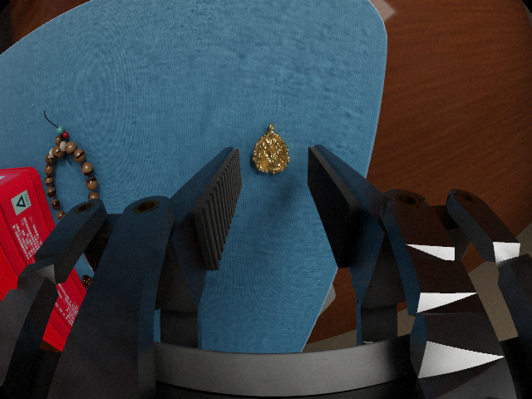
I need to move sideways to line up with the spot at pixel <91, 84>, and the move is twelve centimetres left.
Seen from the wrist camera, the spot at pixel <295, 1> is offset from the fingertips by one centimetre right.
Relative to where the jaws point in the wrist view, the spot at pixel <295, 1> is nine centimetres up.
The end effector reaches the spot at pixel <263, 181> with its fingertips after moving one centimetre left, one centimetre down and two centimetres forward.
